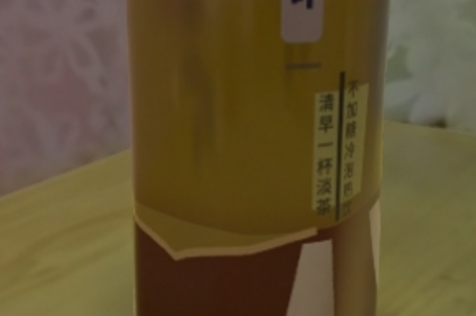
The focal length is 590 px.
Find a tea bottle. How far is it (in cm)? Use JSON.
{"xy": [261, 255], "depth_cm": 12.9}
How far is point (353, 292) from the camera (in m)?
0.15
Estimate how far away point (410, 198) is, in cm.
32.0
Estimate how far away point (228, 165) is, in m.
0.13
